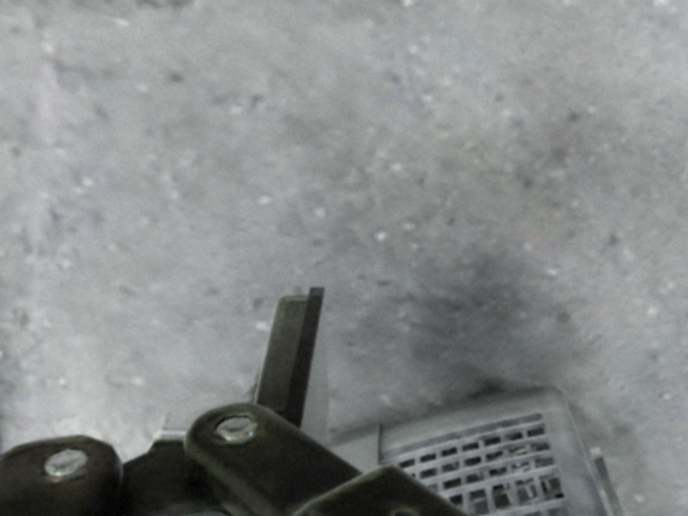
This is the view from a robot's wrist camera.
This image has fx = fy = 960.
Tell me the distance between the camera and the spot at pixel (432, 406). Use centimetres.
32.9
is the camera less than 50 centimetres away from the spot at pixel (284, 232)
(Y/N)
Y
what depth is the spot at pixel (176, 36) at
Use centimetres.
28.2
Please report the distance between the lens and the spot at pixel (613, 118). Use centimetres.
28.5
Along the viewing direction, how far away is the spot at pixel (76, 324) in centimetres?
32.2
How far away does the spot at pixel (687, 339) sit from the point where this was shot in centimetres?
31.4
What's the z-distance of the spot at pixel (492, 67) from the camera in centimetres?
28.1
